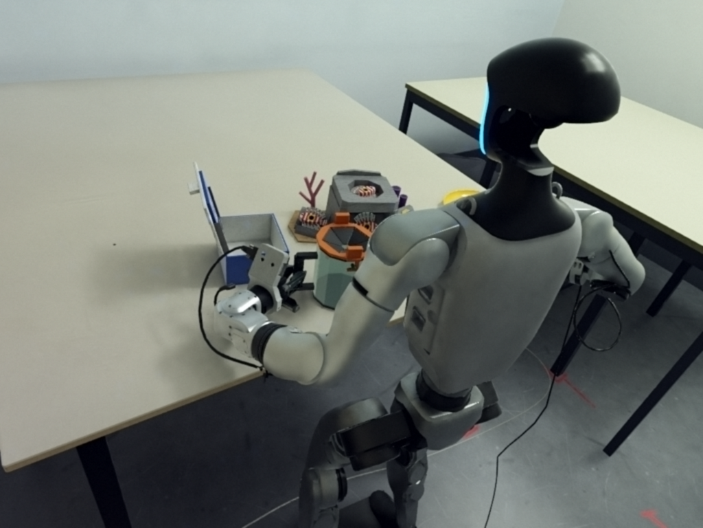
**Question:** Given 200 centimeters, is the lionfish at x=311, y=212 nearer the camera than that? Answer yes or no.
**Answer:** Yes.

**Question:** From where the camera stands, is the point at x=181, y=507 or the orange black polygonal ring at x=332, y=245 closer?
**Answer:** orange black polygonal ring at x=332, y=245

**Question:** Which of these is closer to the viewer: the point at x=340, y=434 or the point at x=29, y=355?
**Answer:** point at x=29, y=355

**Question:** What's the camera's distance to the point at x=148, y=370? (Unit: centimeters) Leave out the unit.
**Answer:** 72.4

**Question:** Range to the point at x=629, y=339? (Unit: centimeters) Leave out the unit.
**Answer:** 217.7

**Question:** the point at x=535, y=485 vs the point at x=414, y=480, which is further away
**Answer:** point at x=535, y=485

